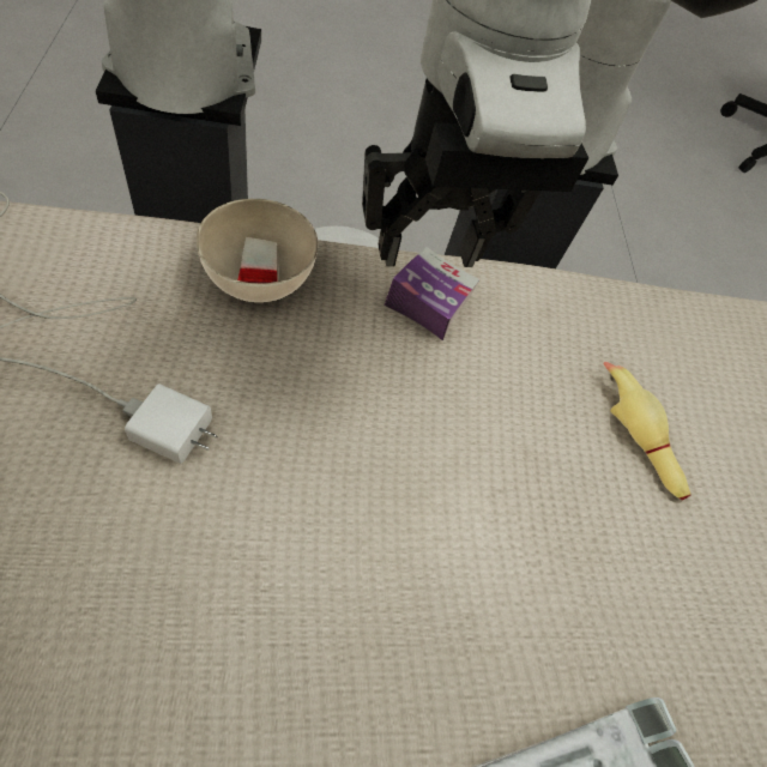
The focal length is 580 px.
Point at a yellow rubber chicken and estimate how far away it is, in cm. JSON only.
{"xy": [642, 430], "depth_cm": 55.3}
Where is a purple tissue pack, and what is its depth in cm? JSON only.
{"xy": [416, 297], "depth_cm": 57.6}
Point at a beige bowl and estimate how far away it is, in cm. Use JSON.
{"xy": [242, 215], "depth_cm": 59.6}
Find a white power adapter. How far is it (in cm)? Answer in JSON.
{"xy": [156, 420], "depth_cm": 47.5}
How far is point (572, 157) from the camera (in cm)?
34.2
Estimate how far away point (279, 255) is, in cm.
61.3
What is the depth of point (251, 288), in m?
0.534
